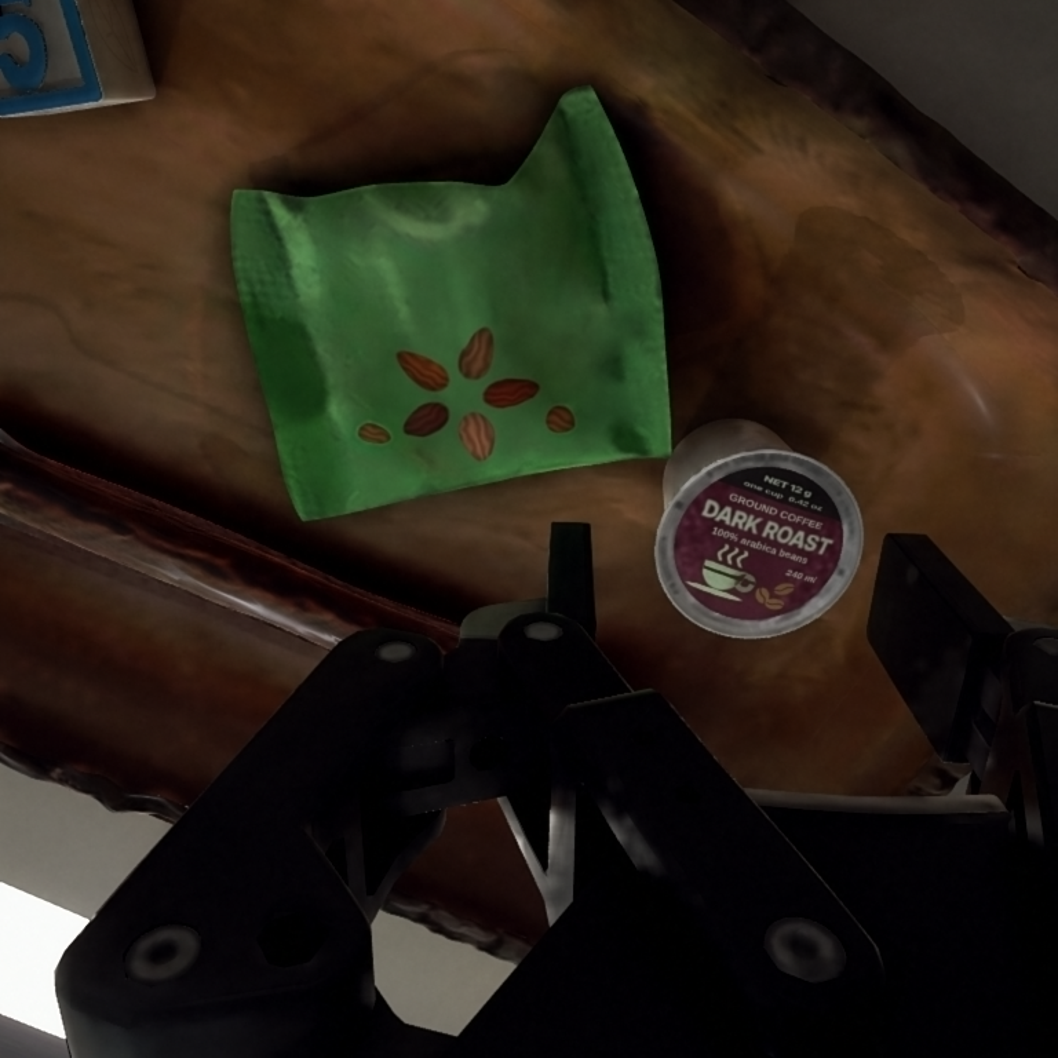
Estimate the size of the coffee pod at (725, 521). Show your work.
Physical size ≈ 5.4 cm
Endpoints: (662, 480), (840, 596)
Size in pixels = sqrt((840 - 662)^2 + (596 - 480)^2) = 212 px
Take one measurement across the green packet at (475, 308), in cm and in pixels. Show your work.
Physical size ≈ 10.5 cm
Endpoints: (254, 364), (656, 264)
Size in pixels = sqrt((656 - 254)^2 + (364 - 264)^2) = 414 px
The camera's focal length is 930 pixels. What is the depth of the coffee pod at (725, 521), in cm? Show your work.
Depth = focal length * physical size / size in pixels = 930 * 5.4 / 212 = 23.7 cm
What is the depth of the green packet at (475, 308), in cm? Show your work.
Depth = focal length * physical size / size in pixels = 930 * 10.5 / 414 = 23.6 cm
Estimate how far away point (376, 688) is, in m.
0.11
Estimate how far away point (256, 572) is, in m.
0.26
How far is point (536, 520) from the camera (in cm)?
27.2
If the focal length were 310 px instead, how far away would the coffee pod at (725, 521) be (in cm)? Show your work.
Depth = focal length * physical size / size in pixels = 310 * 5.4 / 212 = 7.9 cm
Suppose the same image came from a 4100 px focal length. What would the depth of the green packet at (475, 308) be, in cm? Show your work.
Depth = focal length * physical size / size in pixels = 4100 * 10.5 / 414 = 104.0 cm
